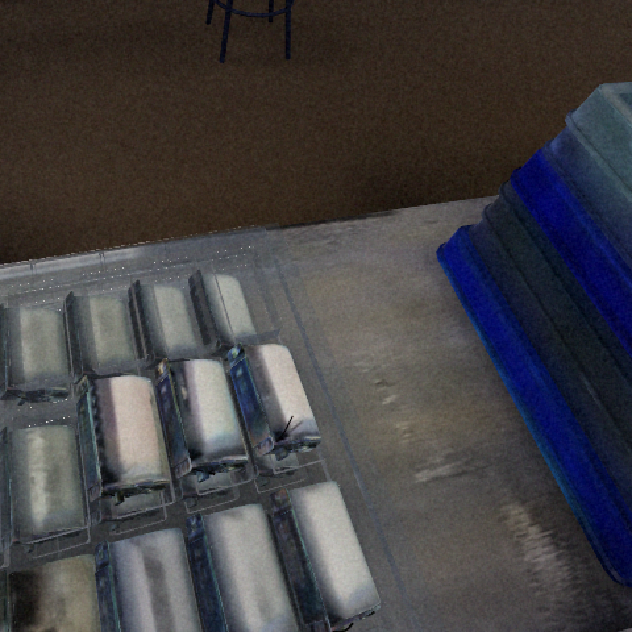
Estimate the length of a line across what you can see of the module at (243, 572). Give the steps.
Actual span ≈ 4.7 cm
Endpoints: (194, 583), (279, 565)
Span in pixels = √((279 - 194)² + (583 - 565)²) = 87 px
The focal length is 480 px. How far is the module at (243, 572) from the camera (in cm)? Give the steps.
Depth = focal length × actual span / span in pixels = 480 × 4.7 / 87 = 25.9 cm
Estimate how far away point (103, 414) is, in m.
0.285
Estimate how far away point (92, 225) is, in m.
1.376
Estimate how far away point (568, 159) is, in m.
0.327
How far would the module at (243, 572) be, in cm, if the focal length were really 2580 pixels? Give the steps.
Depth = focal length × actual span / span in pixels = 2580 × 4.7 / 87 = 139.4 cm
